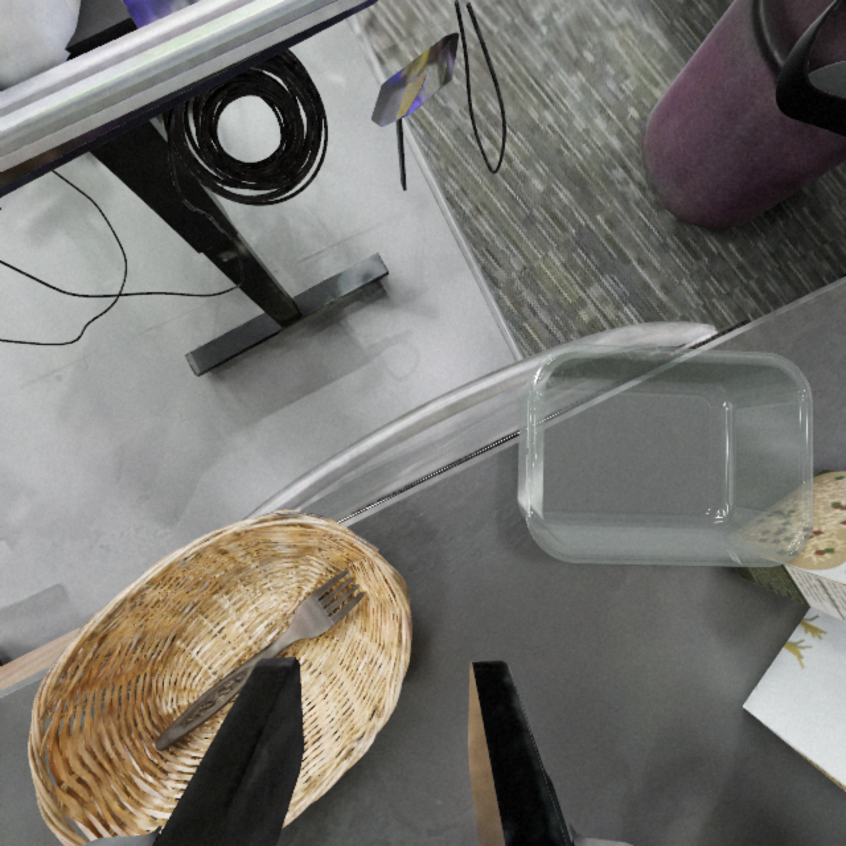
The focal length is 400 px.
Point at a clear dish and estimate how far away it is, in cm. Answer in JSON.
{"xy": [588, 451], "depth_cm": 29.3}
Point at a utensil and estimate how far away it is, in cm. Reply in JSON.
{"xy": [218, 697], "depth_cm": 26.1}
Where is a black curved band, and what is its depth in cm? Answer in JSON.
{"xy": [829, 109], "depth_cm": 69.6}
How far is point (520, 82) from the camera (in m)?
1.219
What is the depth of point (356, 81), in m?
1.194
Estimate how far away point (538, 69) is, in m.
1.223
